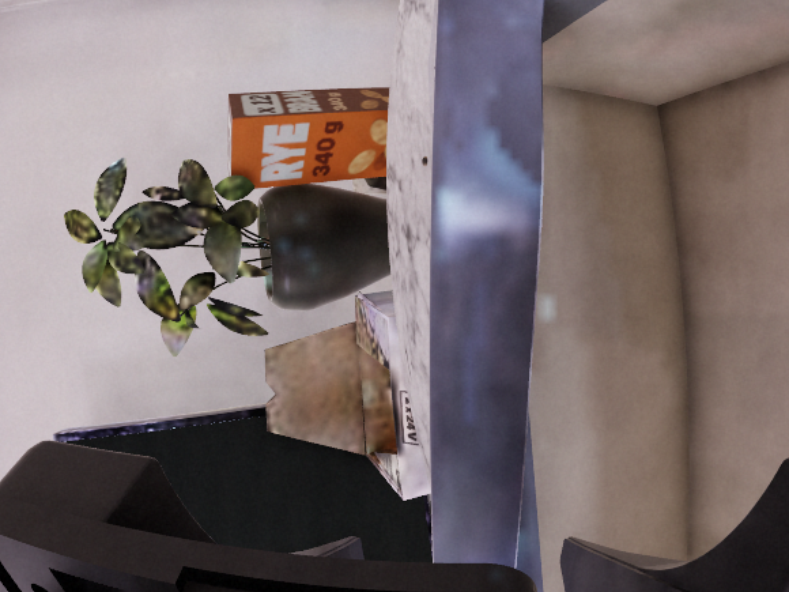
Operator: I want to touch the point at column 735, row 388. How should I move, in my own frame? I need it in m. Use a full sentence.
Robot: The fingertips need to go 0.117 meters to the right, 0.011 meters up and 0.067 meters forward.
Operator: Moving forward 0.1 meters along where it's aimed, does the hand stay short of the point at column 697, row 448? Yes or no?
Robot: no
Operator: Determine the lateral and vertical displacement of the end effector required to align it with the point at column 550, row 8 in the gripper's frame. I need it in m. Tell me briefly.
Robot: Roughly 0.024 meters to the right and 0.150 meters up.
Operator: How big is the sideways gap from the hand to the point at column 697, row 448, and which way? I need it in m. Tell me briefly.
Robot: Approximately 0.111 meters to the right.
Operator: how far forward along the approach axis is the point at column 550, row 8 relative to the finger tips
I need it in m. Tell me briefly.
Robot: I'd say 0.044 meters.
